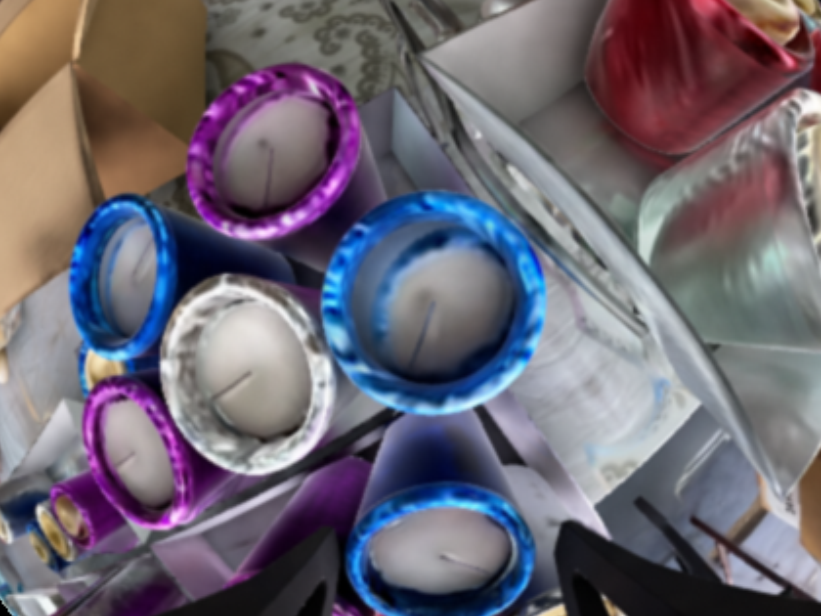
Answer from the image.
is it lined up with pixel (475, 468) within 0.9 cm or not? no
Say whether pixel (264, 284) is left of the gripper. yes
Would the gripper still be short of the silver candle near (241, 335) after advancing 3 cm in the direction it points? no
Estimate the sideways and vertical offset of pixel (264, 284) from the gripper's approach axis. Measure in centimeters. In the gripper frame, pointing the fingers straight at pixel (264, 284) calls for a shift of 4.4 cm to the left and 7.0 cm up.
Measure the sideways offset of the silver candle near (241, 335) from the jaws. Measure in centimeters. To line the gripper up with the silver candle near (241, 335), it needs to move 5.7 cm to the left.
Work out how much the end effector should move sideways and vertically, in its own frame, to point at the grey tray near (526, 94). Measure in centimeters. Aligning the claw with the grey tray near (526, 94) in the gripper's own frame takes 2.0 cm to the right and 11.9 cm up.
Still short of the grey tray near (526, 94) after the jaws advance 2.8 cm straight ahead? no
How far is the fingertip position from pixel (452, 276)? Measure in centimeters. Straight-line range from the fingertips to pixel (452, 276): 7.2 cm.
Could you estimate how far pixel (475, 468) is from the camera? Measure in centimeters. From where the picture was taken, pixel (475, 468) is about 9.2 cm away.
